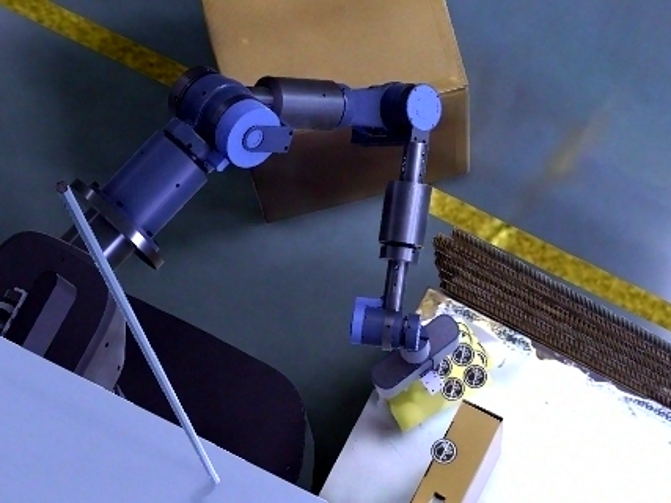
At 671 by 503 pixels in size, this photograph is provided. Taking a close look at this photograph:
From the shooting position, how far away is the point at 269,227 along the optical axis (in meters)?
5.353

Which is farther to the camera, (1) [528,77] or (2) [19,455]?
(1) [528,77]

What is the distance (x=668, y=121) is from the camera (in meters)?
5.369

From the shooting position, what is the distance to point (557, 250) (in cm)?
531.4

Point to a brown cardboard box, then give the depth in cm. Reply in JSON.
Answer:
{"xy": [480, 434], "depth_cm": 417.4}

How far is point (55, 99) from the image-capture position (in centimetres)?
543.8

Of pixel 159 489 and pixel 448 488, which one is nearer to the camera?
pixel 159 489

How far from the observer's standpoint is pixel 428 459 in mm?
4480

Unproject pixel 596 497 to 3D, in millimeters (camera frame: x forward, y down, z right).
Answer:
(4452, 399, 424)

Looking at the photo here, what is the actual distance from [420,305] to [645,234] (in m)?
0.905

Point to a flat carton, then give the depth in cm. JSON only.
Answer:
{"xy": [670, 395], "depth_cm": 448.0}

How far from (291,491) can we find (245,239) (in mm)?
1963

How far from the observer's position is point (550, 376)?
14.781 ft

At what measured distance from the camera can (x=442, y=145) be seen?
5.132 metres

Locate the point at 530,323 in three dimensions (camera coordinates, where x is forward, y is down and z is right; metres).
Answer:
(4.523, 0.118, 0.321)

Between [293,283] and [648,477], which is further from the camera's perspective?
[293,283]

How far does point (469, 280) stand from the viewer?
4546 mm

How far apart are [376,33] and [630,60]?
2.440 feet

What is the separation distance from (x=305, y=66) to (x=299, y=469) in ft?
2.329
